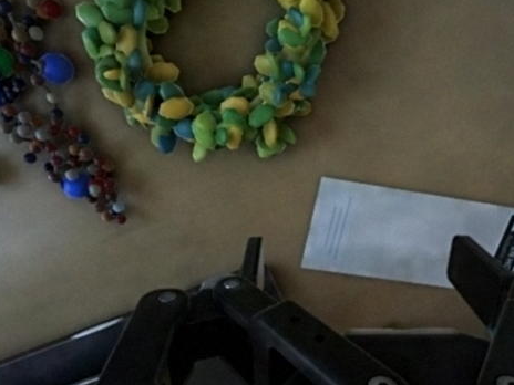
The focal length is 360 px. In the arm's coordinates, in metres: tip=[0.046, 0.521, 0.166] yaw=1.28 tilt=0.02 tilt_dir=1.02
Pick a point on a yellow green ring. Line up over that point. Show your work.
Yellow green ring: at (105, 41)
Spot straight below the gripper: (318, 167)
Gap right in the picture ≈ -0.148 m
Gap up in the picture ≈ 0.096 m
Picture right, in the arm's axes = (cos(yaw), sin(yaw)) = (cos(1.28), sin(1.28)) = (0.287, 0.958)
Picture up, in the arm's axes = (-sin(yaw), cos(yaw)) = (-0.958, 0.287)
Move = gap right × picture right + gap up × picture up = -0.148 × (0.287, 0.958) + 0.096 × (-0.958, 0.287) = (-0.134, -0.114) m
Goal = tip + move = (0.046, 0.521) + (-0.134, -0.114) = (-0.088, 0.407) m
Distance to move = √((-0.134)² + (-0.114)²) = 0.176 m
Lined up before the move (within 0.02 m)? 0.176 ≥ 0.02, so no
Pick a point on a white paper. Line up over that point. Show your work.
White paper: at (412, 237)
Spot straight below the gripper: (318, 167)
Gap right in the picture ≈ 0.090 m
Gap up in the picture ≈ -0.067 m
Picture right, in the arm's axes = (cos(yaw), sin(yaw)) = (cos(1.28), sin(1.28)) = (0.287, 0.958)
Picture up, in the arm's axes = (-sin(yaw), cos(yaw)) = (-0.958, 0.287)
Move = gap right × picture right + gap up × picture up = 0.090 × (0.287, 0.958) + (-0.067) × (-0.958, 0.287) = (0.090, 0.067) m
Goal = tip + move = (0.046, 0.521) + (0.090, 0.067) = (0.136, 0.588) m
Distance to move = √(0.090² + 0.067²) = 0.112 m
Lined up before the move (within 0.02 m)? 0.112 ≥ 0.02, so no
